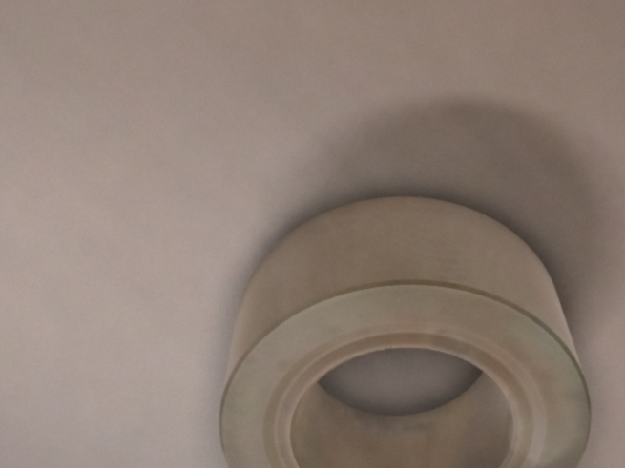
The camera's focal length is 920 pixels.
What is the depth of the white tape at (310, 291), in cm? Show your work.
True size ≈ 4.1 cm
Edge pixels: (220, 439), (566, 323)
Size in the image = sqrt((566 - 220)^2 + (439 - 323)^2) = 365 px
Distance = focal length * true size / size in the image = 920 * 4.1 / 365 = 10.3 cm
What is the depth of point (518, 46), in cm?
10.0
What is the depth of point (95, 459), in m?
0.137
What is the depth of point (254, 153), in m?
0.107
